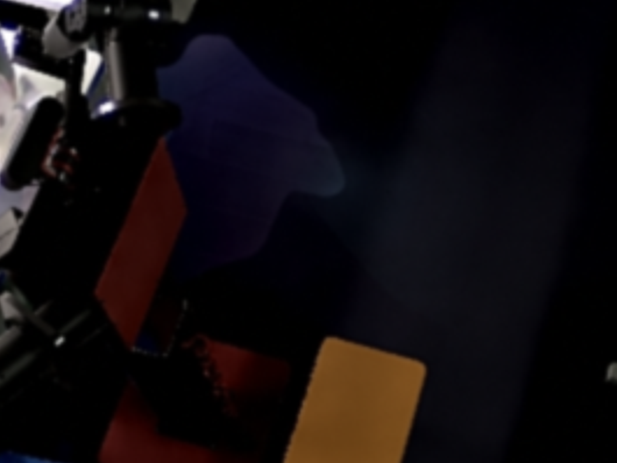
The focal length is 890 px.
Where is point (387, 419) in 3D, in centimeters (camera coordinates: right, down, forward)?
(19.9, 47.6, 219.6)

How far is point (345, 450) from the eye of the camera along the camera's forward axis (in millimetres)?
2163

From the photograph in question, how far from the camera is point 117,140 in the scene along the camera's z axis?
5.150 feet

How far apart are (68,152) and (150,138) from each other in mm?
194

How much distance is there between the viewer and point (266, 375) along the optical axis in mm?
2691

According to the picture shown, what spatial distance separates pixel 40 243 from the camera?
1481mm

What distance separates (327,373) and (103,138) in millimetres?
951

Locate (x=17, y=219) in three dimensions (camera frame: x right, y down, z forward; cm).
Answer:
(-62.1, -2.0, 191.9)

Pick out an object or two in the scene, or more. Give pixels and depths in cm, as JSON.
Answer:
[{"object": "stool", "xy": [357, 408], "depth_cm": 221.2}]

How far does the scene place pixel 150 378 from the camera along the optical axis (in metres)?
2.12

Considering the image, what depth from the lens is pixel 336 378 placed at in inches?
88.65

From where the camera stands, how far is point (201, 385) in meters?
2.29

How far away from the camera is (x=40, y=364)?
1.46 m
